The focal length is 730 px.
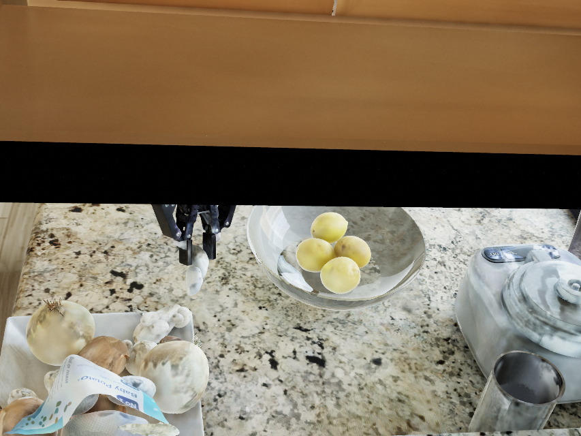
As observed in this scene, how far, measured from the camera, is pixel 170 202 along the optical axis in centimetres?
60.4

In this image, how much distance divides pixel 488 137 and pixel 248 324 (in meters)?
0.589

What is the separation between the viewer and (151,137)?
573 millimetres

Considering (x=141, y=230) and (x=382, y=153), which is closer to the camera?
(x=382, y=153)

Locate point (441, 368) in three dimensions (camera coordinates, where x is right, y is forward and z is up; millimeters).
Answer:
(232, 1125, -232)

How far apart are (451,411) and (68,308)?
56.4cm

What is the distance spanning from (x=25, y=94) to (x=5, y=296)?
188.8cm

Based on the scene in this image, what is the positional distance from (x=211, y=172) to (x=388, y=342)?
25.54 inches

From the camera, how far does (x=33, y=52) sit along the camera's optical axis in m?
0.700

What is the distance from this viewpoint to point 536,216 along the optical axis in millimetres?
1467

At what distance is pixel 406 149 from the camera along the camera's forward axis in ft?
1.980

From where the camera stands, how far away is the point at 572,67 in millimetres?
814

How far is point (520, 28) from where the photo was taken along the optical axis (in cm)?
88.7

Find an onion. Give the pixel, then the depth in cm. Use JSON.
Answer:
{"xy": [166, 366], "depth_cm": 93.9}

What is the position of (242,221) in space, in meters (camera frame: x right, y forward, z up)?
(-0.088, 1.349, -0.006)

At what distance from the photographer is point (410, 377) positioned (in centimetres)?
110.5

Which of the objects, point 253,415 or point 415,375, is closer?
point 253,415

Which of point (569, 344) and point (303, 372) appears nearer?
point (569, 344)

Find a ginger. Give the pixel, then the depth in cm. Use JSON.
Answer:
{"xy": [199, 272], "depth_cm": 101.6}
